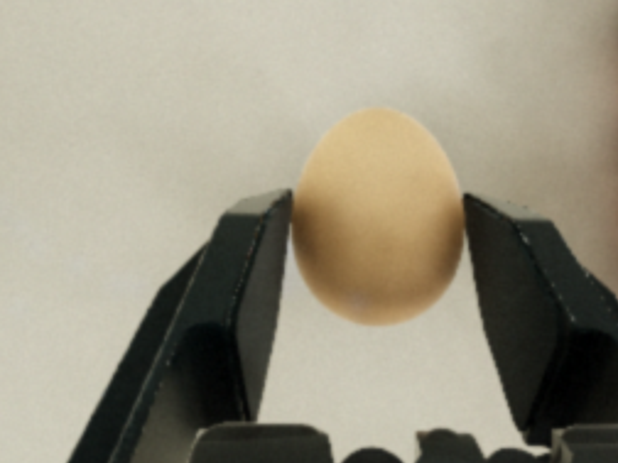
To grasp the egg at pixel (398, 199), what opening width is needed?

39 mm.

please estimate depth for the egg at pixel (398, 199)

92 mm.

